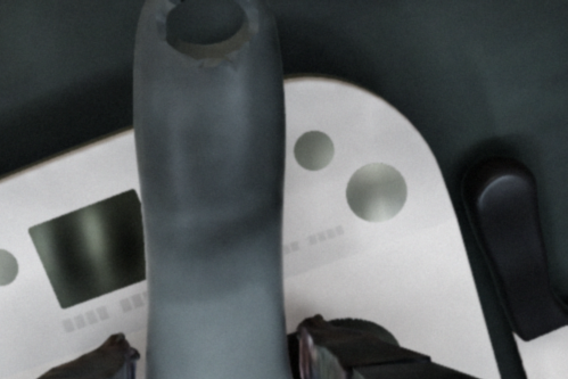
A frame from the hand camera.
gap fingertips the toy paring knife	93 mm
